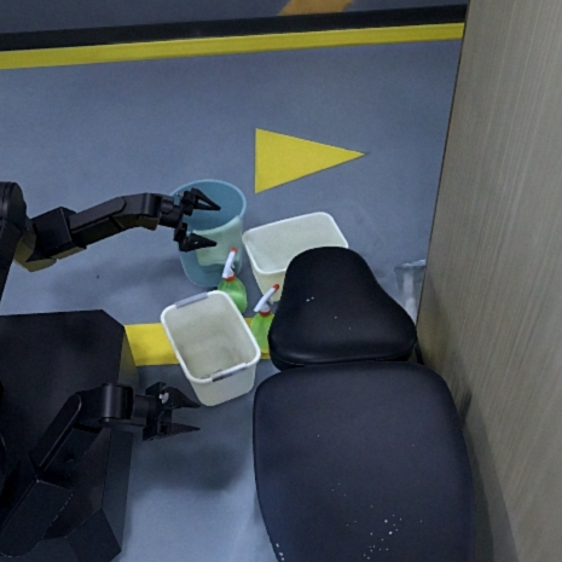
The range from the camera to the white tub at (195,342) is 1.95 metres.
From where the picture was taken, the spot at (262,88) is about 2.96 metres away.
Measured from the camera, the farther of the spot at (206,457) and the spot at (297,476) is the spot at (206,457).
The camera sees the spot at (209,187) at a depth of 2.17 metres.
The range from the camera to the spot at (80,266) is 2.28 metres.
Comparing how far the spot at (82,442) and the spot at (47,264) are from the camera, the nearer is the spot at (82,442).
